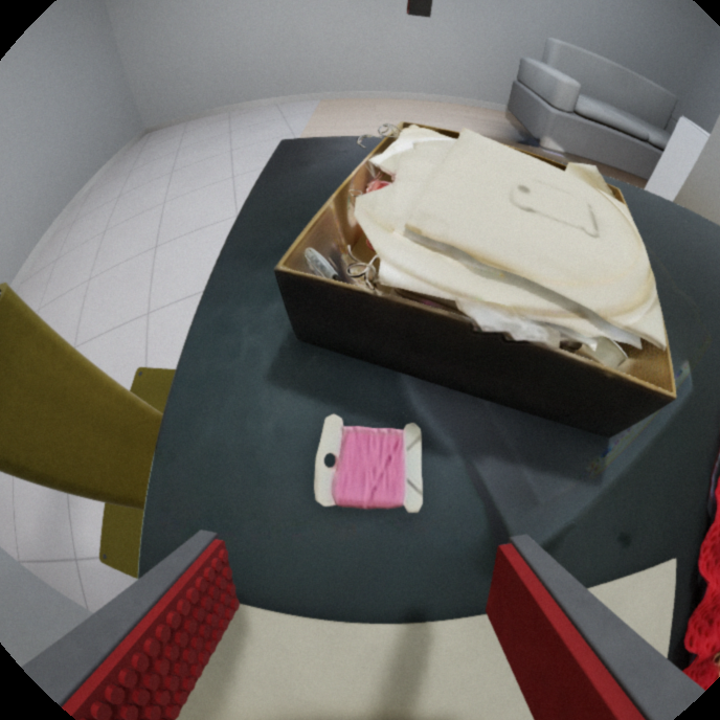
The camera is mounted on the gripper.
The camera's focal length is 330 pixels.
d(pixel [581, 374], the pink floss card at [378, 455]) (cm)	8.2
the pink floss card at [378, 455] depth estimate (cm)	12.3
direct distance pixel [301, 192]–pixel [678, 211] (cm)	43.6
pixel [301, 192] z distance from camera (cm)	21.9
